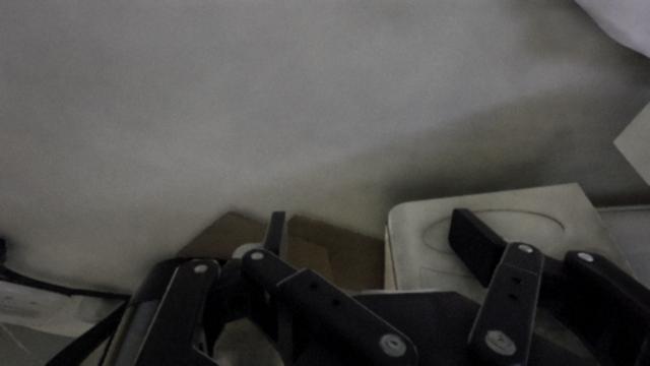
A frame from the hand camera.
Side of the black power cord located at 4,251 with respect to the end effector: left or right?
left
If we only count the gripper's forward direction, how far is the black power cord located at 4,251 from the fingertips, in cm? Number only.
8.9
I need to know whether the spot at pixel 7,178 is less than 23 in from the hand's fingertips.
Yes.
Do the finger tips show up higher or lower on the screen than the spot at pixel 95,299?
Higher.
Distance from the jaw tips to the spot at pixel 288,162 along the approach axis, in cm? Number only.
3.0
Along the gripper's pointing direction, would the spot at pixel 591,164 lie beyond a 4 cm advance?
No.
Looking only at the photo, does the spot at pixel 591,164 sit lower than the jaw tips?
No.
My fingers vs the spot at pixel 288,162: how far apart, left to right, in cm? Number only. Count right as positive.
-4.3
